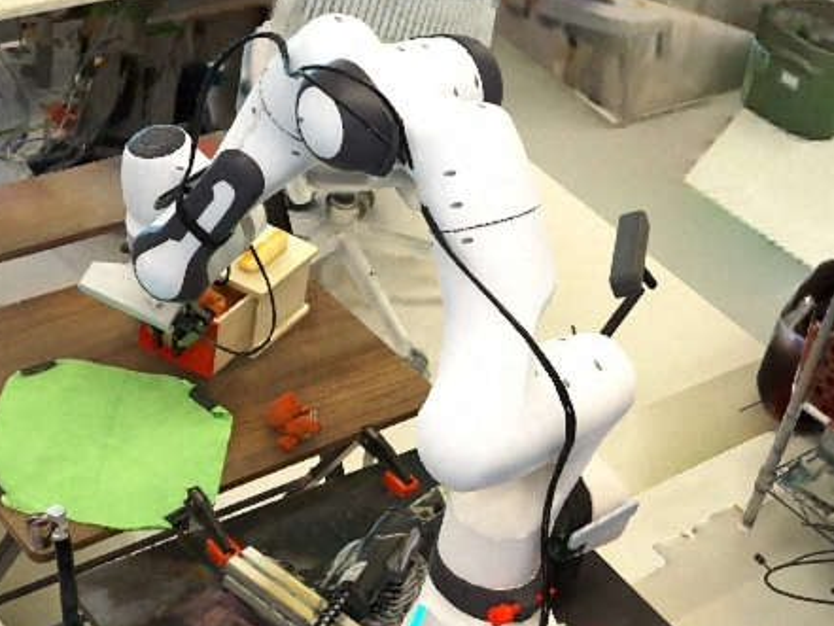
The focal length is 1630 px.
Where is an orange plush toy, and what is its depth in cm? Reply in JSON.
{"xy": [286, 418], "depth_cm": 210.3}
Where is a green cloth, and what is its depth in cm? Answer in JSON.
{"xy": [156, 447], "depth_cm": 206.3}
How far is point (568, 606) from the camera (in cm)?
195.3
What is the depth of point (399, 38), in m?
3.032
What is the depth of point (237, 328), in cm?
217.7
